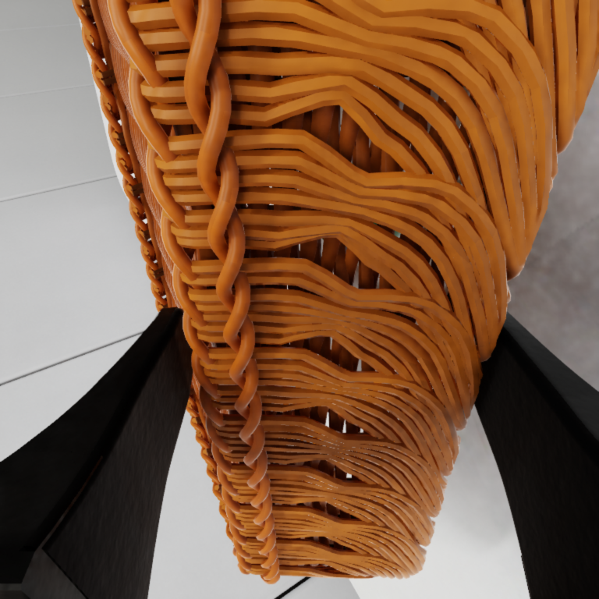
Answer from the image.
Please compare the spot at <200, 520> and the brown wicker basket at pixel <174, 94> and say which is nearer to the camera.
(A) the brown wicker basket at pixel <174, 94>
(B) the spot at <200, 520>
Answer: (A) the brown wicker basket at pixel <174, 94>
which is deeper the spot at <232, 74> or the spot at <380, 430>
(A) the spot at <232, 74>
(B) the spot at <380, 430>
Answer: (B) the spot at <380, 430>
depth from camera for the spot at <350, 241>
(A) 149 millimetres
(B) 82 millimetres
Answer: (B) 82 millimetres
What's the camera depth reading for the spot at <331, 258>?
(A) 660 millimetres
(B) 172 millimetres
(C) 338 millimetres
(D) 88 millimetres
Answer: (D) 88 millimetres
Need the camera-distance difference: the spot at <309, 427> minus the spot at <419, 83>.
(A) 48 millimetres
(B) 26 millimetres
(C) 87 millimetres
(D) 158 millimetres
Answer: (A) 48 millimetres
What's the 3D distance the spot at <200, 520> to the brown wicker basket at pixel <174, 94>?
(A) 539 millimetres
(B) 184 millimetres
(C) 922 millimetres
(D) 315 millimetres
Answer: (A) 539 millimetres
